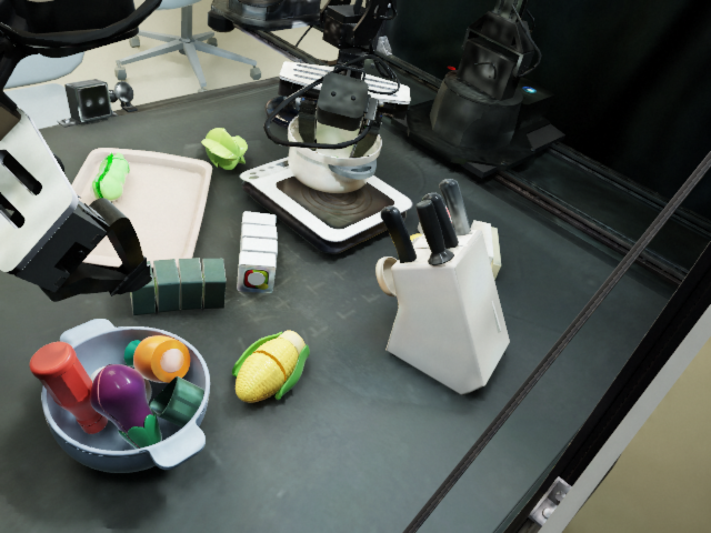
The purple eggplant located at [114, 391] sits 43.6 centimeters from the camera.
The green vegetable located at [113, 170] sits 71.6 centimeters from the camera.
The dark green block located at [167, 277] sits 58.0 centimeters from the camera.
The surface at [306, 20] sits 124.4 centimeters from the camera.
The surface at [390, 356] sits 60.8 centimeters from the camera.
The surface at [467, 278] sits 53.6 centimeters from the camera.
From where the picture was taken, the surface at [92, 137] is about 81.3 centimeters away.
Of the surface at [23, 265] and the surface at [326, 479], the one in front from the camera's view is the surface at [23, 265].
